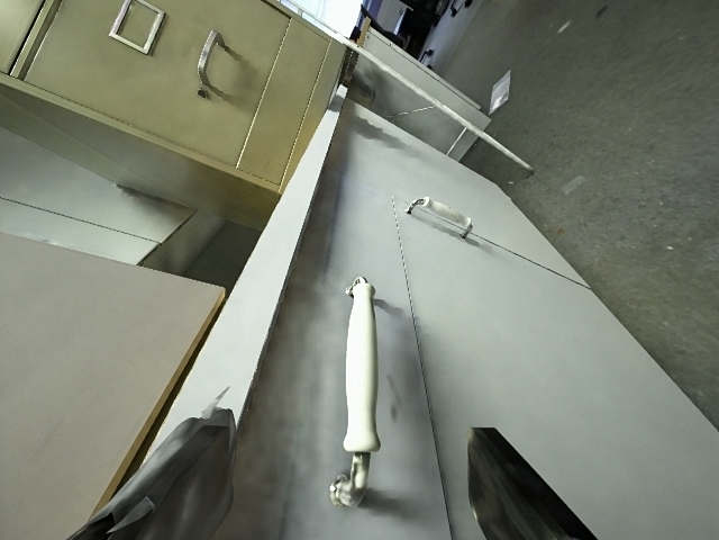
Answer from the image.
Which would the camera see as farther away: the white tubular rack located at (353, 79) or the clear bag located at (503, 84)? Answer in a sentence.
When the white tubular rack located at (353, 79) and the clear bag located at (503, 84) are compared by camera distance, the farther is the clear bag.
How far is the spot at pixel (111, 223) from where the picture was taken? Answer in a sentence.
The spot at pixel (111, 223) lies at roughly 79.9 cm from the camera.
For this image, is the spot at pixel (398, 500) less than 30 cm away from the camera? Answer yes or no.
yes
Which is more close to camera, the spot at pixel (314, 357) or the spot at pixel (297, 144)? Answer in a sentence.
Comparing how far the spot at pixel (314, 357) and the spot at pixel (297, 144) are from the camera, the nearer is the spot at pixel (314, 357).
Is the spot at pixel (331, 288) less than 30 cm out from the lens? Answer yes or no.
yes
